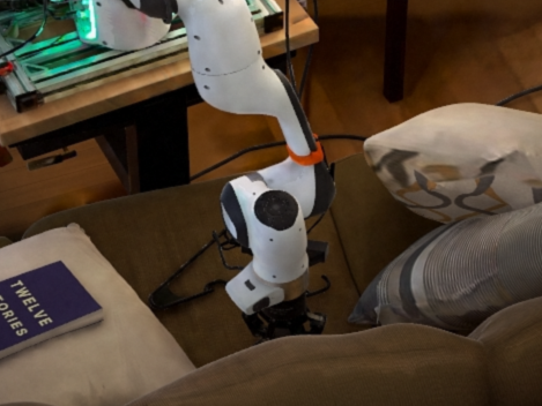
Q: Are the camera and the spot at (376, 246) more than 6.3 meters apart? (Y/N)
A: N
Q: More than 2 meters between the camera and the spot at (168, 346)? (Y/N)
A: Y
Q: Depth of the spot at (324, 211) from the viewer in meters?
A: 3.25 meters
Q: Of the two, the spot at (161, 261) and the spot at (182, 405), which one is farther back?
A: the spot at (161, 261)
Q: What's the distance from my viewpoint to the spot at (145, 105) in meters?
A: 3.59 meters
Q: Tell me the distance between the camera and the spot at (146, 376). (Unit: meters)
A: 3.25 meters
